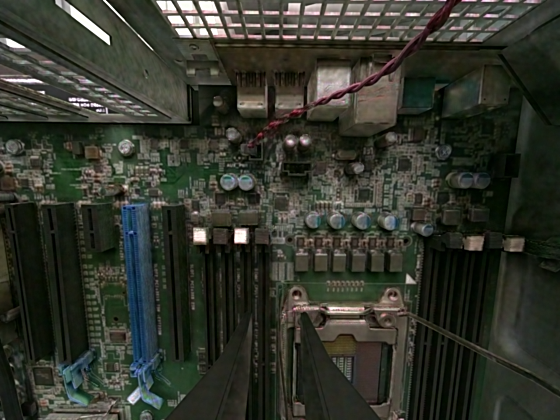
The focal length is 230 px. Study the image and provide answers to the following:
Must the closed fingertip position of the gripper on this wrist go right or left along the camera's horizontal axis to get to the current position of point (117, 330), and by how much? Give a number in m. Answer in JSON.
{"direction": "left", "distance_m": 0.096}

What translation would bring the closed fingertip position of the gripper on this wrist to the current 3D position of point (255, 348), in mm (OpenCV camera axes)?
(-13, 31, 34)

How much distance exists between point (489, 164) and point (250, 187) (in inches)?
5.17

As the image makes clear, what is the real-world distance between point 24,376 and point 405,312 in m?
0.231

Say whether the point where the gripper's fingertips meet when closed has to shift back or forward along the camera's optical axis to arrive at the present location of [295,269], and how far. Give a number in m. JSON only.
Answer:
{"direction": "forward", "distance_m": 0.020}

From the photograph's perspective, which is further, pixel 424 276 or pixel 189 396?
pixel 424 276

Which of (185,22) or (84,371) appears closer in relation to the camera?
(185,22)

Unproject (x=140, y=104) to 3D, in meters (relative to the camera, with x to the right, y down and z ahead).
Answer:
(-0.055, -0.042, 0.092)

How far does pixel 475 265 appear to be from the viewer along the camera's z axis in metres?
0.135

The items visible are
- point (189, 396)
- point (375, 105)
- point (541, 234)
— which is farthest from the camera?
point (541, 234)

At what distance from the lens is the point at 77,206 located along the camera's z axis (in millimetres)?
129

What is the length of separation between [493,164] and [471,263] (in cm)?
5.6

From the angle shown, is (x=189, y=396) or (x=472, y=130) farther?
(x=472, y=130)

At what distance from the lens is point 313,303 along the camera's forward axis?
136 millimetres

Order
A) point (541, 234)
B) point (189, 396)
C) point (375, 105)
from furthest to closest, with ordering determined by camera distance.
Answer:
point (541, 234) > point (375, 105) > point (189, 396)

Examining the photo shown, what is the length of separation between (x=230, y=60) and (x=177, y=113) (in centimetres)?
3.8

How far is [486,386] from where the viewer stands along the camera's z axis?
146 millimetres

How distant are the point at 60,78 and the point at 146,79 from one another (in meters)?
0.025

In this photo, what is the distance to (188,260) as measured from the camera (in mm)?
133

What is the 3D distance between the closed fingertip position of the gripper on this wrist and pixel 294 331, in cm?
4.0

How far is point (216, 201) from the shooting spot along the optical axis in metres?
0.128

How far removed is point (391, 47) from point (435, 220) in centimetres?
9.3

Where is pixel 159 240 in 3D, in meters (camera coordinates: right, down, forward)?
(-0.068, 0.017, 0.132)

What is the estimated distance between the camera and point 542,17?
0.237 feet

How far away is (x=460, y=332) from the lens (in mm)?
137

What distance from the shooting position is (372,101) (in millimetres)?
95

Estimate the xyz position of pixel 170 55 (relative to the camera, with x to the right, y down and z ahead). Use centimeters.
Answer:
(-4.5, -6.3, 9.6)
